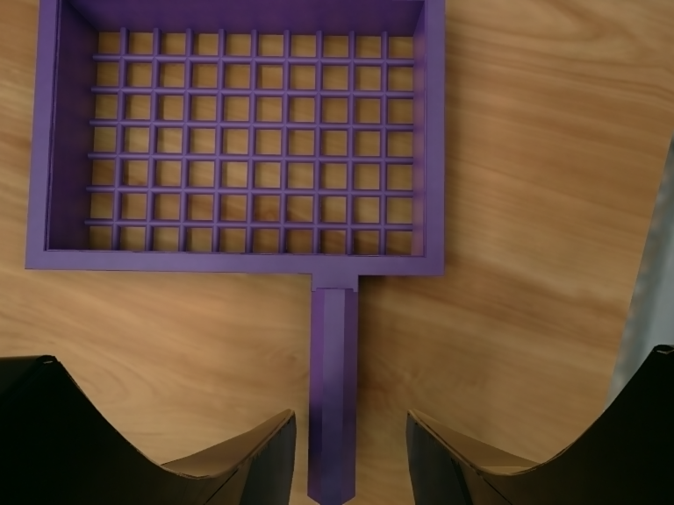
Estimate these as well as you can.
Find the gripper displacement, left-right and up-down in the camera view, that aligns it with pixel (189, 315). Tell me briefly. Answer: Move 6 centimeters left and 2 centimeters up to align with pixel (189, 315).
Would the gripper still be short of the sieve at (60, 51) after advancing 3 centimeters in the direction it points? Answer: Yep.
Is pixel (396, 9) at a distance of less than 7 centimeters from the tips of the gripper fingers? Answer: Nope.
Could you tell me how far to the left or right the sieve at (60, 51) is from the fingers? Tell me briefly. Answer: It comes to 10 centimeters left.
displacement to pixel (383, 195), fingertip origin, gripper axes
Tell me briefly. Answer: 2 centimeters right, 6 centimeters up and 5 centimeters forward in the hand's frame.
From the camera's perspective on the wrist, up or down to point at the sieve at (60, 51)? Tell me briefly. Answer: Up from the camera's view.
